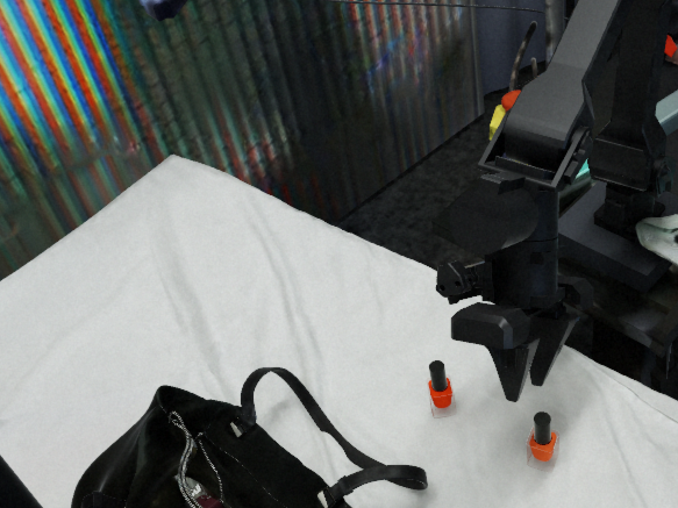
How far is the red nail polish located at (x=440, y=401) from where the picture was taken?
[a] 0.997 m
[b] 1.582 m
[a]

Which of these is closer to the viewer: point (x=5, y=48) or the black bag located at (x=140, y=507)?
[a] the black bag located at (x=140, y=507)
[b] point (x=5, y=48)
[a]

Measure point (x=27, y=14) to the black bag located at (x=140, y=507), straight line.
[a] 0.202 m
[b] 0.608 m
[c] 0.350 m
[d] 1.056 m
[d]

